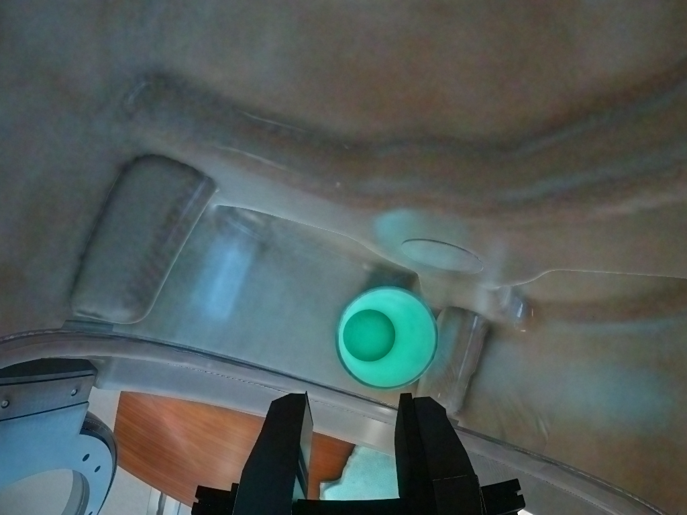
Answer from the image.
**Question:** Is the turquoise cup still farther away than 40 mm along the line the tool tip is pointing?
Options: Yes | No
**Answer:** Yes

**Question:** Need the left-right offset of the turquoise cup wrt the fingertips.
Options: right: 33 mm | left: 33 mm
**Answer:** right: 33 mm

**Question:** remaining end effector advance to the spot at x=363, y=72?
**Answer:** 6 mm

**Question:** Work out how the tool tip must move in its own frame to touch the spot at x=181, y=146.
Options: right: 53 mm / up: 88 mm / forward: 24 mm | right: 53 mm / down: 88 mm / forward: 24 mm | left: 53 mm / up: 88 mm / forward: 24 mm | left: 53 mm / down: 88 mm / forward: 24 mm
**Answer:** left: 53 mm / up: 88 mm / forward: 24 mm

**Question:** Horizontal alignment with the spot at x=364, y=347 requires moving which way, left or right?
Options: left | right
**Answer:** right

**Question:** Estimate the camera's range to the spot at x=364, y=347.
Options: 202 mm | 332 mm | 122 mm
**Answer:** 202 mm

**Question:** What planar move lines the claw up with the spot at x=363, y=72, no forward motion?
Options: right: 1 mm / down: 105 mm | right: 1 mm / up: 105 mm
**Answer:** right: 1 mm / up: 105 mm

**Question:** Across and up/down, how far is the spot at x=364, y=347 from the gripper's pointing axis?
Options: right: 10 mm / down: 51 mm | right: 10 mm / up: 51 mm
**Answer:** right: 10 mm / down: 51 mm

